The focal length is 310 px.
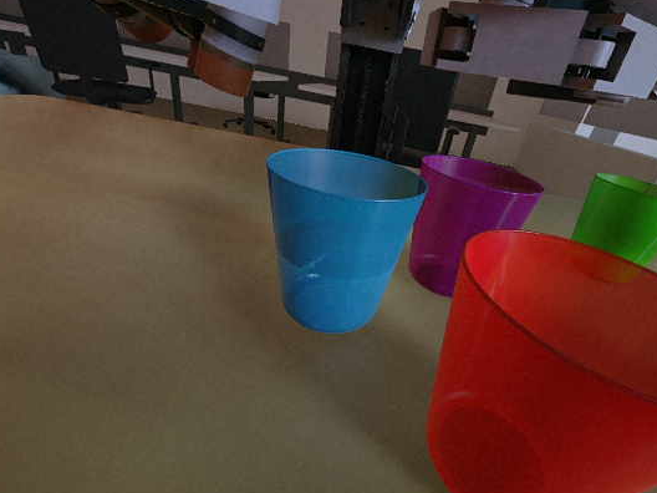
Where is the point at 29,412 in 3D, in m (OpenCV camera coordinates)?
(-0.107, 0.061, 0.127)

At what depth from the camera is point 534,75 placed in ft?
0.429

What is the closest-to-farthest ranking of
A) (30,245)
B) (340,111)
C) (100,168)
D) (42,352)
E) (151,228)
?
1. (42,352)
2. (30,245)
3. (151,228)
4. (100,168)
5. (340,111)

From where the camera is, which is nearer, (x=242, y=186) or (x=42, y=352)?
(x=42, y=352)

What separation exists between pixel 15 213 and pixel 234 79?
282 millimetres

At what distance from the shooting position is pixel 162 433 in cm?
12.3

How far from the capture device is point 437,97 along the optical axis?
5.029ft

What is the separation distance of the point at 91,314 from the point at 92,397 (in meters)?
0.053

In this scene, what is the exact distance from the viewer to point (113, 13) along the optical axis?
0.526m

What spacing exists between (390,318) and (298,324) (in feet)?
0.184

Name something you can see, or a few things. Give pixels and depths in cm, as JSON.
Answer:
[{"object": "blue plastic cup", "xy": [361, 228], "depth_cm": 12.7}]

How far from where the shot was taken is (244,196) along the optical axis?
333 millimetres

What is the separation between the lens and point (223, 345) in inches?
6.34

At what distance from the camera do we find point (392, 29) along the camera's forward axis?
26.70 inches

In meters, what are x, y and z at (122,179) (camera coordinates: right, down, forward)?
(-0.193, -0.063, 0.330)

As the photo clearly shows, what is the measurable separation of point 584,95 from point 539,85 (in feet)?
0.151

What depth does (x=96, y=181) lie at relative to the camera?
0.319 meters

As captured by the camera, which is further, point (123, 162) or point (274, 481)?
point (123, 162)
